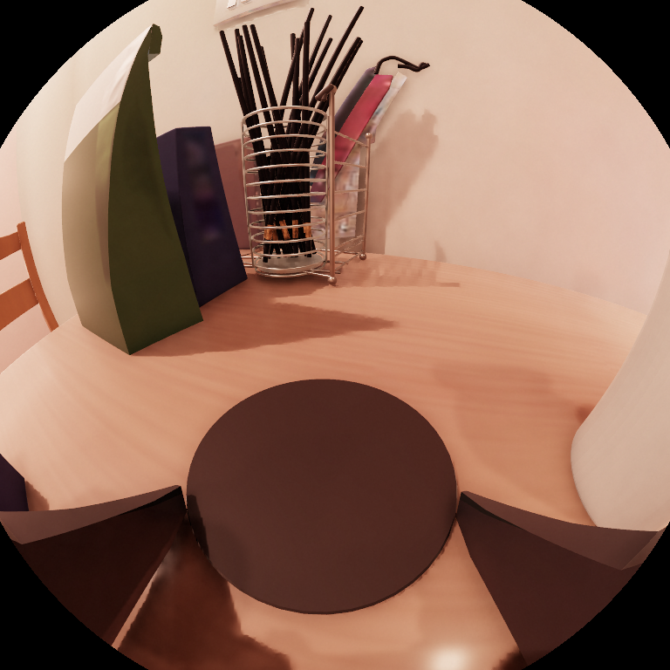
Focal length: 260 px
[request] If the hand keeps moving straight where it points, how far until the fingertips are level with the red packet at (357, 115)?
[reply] 0.144 metres
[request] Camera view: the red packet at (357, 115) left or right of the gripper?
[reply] right
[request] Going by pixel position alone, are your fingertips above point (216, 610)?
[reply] yes
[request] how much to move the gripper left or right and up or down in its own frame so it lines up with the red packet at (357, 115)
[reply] 0.029 metres right, 0.293 metres up
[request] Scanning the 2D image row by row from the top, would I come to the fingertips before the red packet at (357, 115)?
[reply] no
